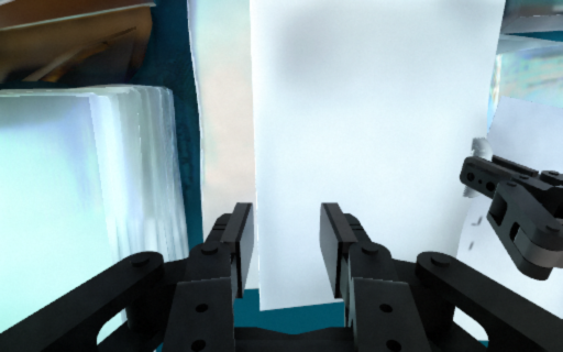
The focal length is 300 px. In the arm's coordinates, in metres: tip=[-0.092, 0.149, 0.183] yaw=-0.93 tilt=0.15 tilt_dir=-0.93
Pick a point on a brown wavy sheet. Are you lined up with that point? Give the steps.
Brown wavy sheet: pixel (31, 55)
Where the gripper would land: (266, 172)
Gap right in the picture ≈ -0.215 m
Gap up in the picture ≈ 0.088 m
Picture right, in the arm's axes = (cos(yaw), sin(yaw)) = (cos(-0.93), sin(-0.93)) = (0.598, -0.802)
Picture up, in the arm's axes = (-sin(yaw), cos(yaw)) = (0.802, 0.598)
Move = gap right × picture right + gap up × picture up = -0.215 × (0.598, -0.802) + 0.088 × (0.802, 0.598) = (-0.058, 0.225) m
Goal = tip + move = (-0.092, 0.149) + (-0.058, 0.225) = (-0.150, 0.374) m
Distance to move = √((-0.058)² + 0.225²) = 0.232 m
Lined up (within 0.02 m)? 0.232 ≥ 0.02, so no
